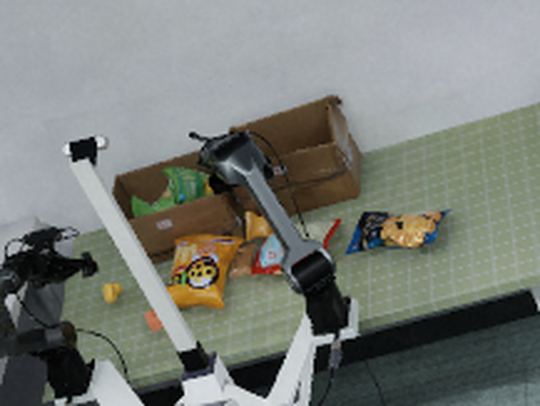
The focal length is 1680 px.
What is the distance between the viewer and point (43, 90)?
404.1cm

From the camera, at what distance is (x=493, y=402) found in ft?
13.801

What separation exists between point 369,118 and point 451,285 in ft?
1.992

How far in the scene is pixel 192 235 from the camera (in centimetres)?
401.0

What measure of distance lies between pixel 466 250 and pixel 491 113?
19.09 inches

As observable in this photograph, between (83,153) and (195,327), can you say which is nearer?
(83,153)

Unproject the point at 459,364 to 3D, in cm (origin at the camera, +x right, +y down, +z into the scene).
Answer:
(49.3, 42.1, 436.0)

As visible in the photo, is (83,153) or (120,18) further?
(120,18)

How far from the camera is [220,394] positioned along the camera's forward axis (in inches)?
137.39

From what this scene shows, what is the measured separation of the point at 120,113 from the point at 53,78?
0.182 m

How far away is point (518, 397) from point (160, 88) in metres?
1.177

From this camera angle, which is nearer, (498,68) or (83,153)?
(83,153)

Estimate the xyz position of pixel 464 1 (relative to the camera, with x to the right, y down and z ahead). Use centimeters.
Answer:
(44.3, -46.0, 382.3)

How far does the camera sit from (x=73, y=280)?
164.02 inches

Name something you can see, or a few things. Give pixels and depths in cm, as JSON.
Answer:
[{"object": "orange snack bag", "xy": [197, 285], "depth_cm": 383.6}]

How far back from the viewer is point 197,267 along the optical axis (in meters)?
3.862

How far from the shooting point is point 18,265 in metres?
3.479

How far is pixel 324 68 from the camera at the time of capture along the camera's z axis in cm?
395.7
